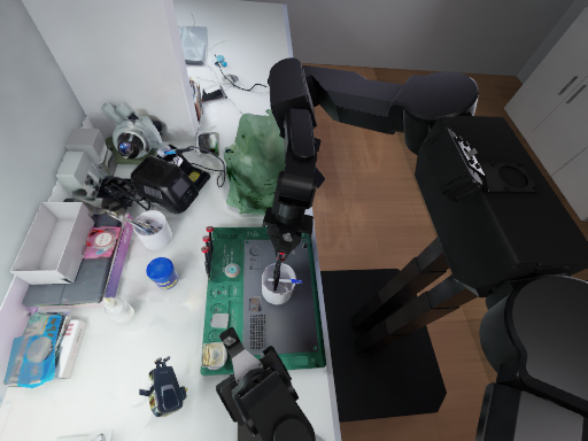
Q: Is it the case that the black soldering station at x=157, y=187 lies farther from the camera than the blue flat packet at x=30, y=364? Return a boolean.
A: true
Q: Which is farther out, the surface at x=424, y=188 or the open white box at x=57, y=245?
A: the open white box at x=57, y=245
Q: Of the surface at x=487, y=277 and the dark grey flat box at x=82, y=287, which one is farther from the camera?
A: the dark grey flat box at x=82, y=287
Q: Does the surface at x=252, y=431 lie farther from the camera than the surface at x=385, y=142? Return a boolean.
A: false
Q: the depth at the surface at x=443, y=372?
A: 58.1 inches
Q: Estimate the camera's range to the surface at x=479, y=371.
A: 58.9 inches
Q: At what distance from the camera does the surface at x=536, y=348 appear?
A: 12.2 inches
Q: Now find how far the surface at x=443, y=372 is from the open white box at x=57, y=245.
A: 65.6 inches
